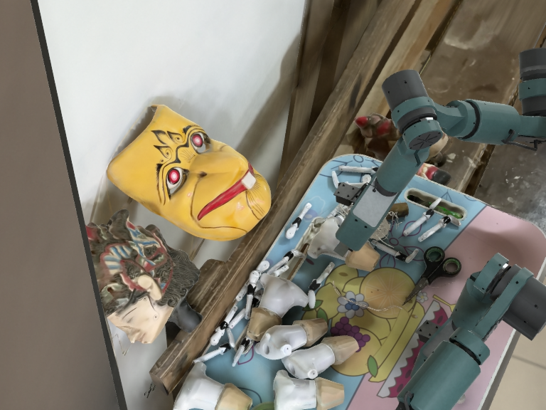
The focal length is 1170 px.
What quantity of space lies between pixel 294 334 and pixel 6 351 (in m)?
0.689

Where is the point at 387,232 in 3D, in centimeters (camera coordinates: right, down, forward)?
(18.2, 4.4, 187.4)

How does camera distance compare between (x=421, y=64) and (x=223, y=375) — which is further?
(x=421, y=64)

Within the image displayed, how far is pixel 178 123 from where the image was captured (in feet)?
5.926

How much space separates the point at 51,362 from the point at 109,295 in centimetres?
42.7

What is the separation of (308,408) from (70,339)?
1.750 ft

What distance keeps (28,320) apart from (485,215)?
992 millimetres

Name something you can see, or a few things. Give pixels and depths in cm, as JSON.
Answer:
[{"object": "white rod", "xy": [224, 350], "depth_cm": 172.5}, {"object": "white torso", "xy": [274, 305], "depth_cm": 174.7}, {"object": "yellow mask", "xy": [215, 174], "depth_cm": 176.7}]

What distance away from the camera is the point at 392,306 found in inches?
70.73

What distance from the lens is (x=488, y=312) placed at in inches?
55.75

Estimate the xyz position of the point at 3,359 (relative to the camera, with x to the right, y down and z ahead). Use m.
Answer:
(-0.245, 0.140, 1.068)

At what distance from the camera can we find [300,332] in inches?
67.16

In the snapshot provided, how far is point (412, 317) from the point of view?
1.786m

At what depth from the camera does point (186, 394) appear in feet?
5.427

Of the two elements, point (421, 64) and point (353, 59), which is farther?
point (421, 64)

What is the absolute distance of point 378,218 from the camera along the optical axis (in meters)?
1.642

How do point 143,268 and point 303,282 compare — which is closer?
point 143,268

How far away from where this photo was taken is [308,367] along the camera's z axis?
5.455ft
